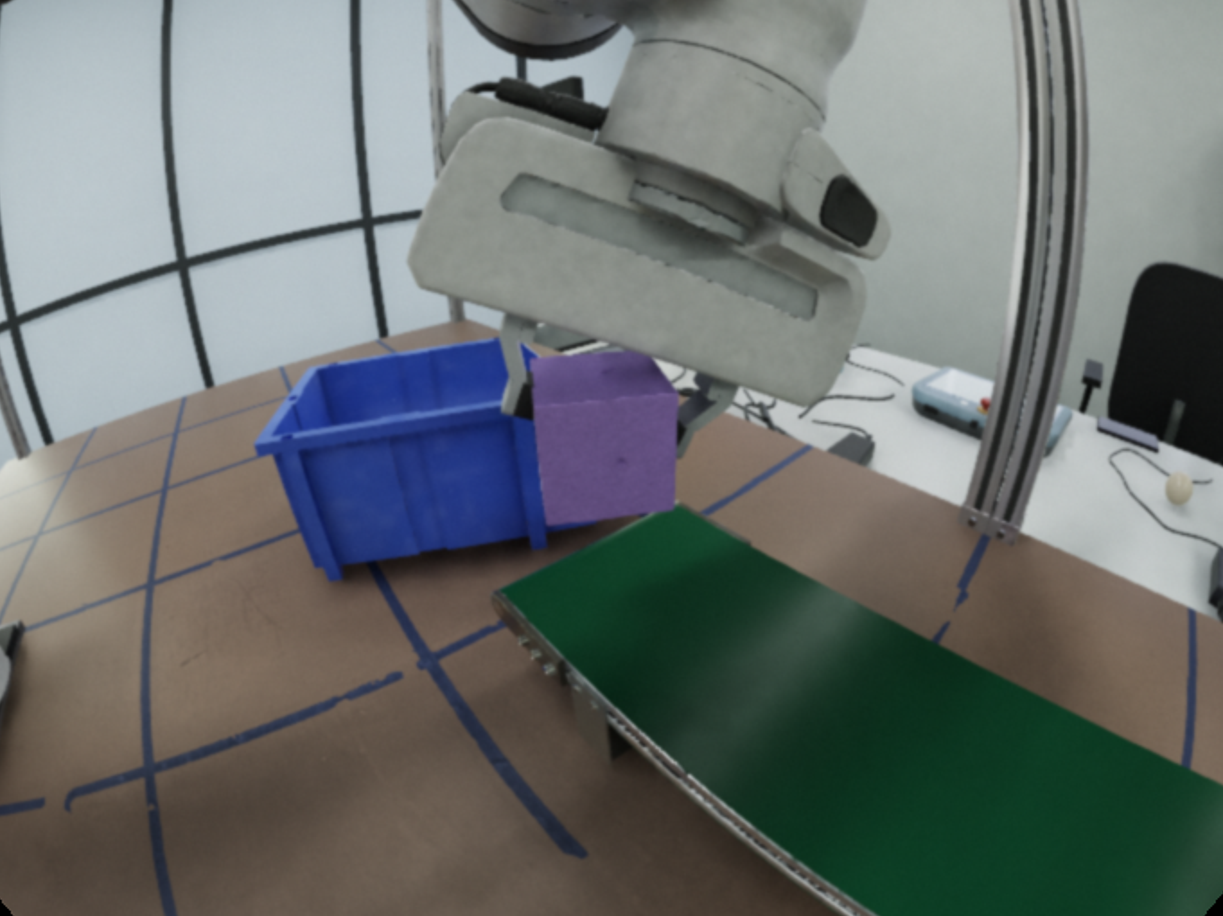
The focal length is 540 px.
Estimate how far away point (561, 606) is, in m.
0.304
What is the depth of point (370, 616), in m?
0.383
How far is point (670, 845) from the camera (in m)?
0.217
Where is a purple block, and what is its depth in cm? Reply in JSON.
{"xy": [625, 428], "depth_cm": 22.3}
